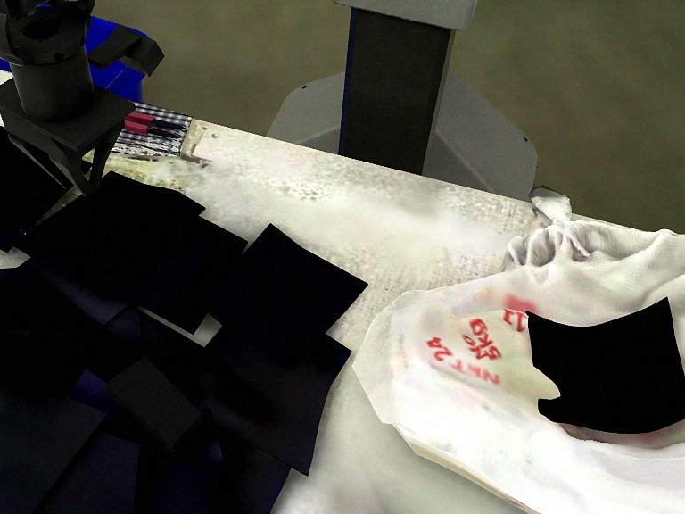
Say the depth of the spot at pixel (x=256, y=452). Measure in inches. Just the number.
22.8
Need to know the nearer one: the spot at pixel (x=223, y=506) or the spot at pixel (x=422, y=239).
spot at pixel (x=223, y=506)
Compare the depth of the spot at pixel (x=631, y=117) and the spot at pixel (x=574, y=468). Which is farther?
spot at pixel (x=631, y=117)
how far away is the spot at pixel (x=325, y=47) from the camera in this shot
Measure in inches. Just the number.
86.7
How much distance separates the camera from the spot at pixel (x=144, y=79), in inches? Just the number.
80.9
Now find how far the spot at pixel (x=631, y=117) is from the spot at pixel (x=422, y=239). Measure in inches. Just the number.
61.7
